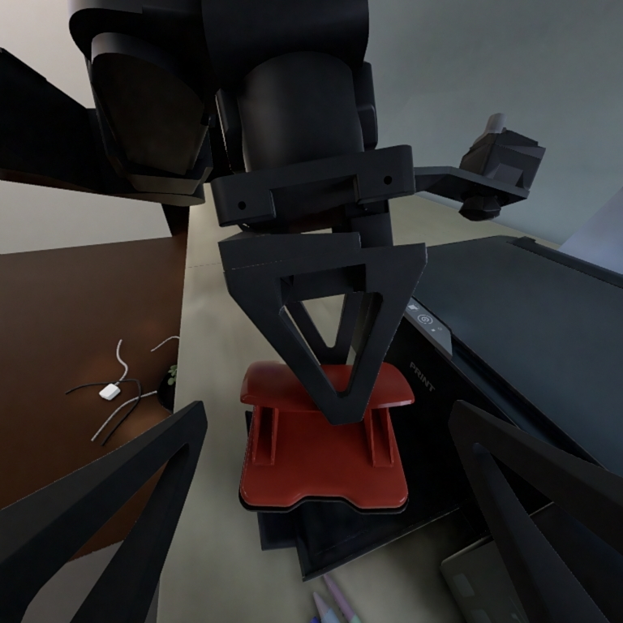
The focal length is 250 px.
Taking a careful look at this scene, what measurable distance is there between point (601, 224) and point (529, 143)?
16.60 inches

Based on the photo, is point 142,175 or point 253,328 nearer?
point 142,175

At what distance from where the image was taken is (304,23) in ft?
0.269

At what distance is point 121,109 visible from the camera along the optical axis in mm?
132

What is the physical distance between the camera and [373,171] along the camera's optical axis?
74mm

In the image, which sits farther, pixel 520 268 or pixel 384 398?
pixel 520 268

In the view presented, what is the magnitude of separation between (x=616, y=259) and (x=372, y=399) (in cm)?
46.9

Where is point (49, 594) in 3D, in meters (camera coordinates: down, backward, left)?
(0.616, -0.537, 0.572)

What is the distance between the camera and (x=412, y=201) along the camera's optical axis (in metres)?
1.306

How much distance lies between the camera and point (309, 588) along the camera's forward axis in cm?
21.7

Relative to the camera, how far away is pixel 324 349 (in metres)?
0.166

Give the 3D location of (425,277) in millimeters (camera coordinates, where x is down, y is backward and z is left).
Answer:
(-42, -308, -142)

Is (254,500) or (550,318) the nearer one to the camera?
(254,500)

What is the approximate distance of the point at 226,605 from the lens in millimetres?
209

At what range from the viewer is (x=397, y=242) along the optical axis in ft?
2.808

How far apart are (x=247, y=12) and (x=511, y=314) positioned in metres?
0.298

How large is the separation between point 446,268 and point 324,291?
11.84 inches
